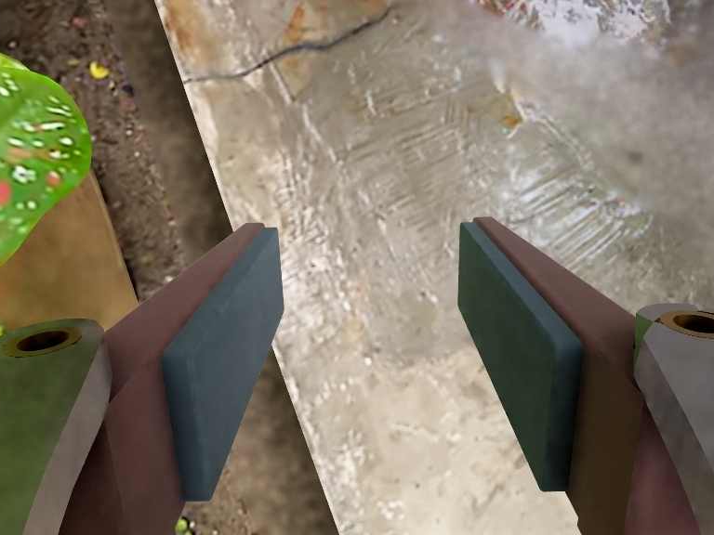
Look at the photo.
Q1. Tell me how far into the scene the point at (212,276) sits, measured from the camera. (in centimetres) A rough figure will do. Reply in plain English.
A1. Roughly 8 cm.

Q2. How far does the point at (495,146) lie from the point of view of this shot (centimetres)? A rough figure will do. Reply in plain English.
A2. It's roughly 34 cm from the lens.

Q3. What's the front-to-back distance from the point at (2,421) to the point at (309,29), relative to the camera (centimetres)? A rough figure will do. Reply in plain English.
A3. The gap is 31 cm.

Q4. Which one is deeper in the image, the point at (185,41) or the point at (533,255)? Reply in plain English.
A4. Looks like the point at (185,41).

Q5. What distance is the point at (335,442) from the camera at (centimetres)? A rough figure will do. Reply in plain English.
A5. Somewhere near 32 cm.

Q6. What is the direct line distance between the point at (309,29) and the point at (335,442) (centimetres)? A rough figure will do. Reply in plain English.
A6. About 26 cm apart.

